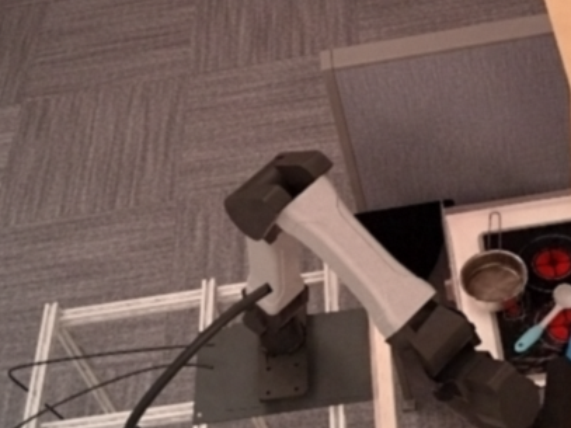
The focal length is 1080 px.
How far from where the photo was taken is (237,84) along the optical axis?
3059 mm

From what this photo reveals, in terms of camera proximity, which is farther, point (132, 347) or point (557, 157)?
point (132, 347)

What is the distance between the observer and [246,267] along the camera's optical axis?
2584 millimetres

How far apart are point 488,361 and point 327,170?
0.270m

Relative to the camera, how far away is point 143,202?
2812 mm

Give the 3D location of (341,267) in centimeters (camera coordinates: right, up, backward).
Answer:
(6.1, -5.8, -117.3)

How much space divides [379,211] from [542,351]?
1.381ft

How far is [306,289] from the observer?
4.757 feet

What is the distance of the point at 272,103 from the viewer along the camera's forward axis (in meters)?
2.972

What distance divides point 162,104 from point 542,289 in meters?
1.733

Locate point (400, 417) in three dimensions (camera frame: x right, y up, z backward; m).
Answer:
(0.236, -0.417, -2.211)

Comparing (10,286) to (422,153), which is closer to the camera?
(422,153)

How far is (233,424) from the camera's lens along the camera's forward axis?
2292 millimetres

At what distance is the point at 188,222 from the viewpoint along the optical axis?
107.42 inches

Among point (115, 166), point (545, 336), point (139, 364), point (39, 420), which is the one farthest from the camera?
point (115, 166)

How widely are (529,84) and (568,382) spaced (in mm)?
583

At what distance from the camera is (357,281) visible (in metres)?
1.166
